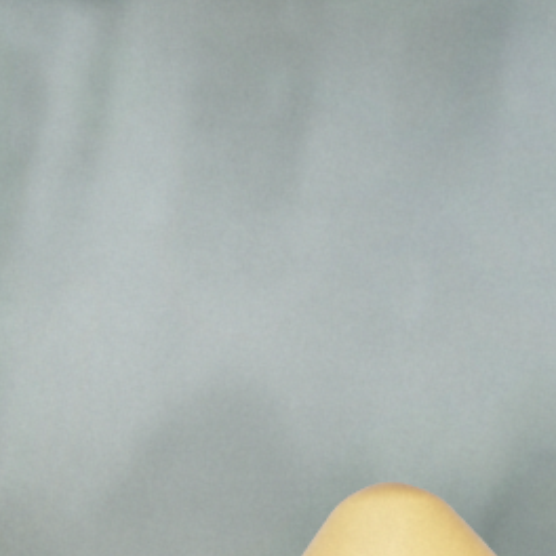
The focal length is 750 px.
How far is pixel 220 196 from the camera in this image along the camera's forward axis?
131 millimetres

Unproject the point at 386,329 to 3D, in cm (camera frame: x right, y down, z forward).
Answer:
(1.9, 0.8, 13.0)

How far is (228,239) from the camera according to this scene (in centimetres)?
13.2

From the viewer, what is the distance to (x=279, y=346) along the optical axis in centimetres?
13.2

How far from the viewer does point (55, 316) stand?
135 millimetres

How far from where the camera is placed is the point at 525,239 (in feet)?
0.41

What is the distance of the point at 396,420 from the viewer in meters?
0.13

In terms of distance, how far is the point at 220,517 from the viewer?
5.29 inches

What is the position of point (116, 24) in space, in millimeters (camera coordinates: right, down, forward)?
(-28, -45, 132)

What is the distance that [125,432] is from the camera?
13.5cm

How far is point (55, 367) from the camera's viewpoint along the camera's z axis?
5.35 inches
